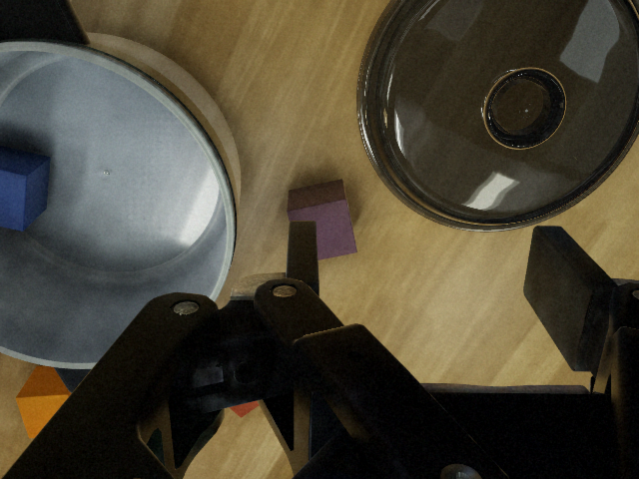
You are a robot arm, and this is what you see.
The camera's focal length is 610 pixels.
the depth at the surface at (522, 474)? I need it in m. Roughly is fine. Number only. 0.08
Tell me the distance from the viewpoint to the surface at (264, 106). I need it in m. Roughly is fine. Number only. 0.26
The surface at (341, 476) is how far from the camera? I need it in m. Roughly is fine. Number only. 0.08
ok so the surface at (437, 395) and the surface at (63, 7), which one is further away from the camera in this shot surface at (63, 7)
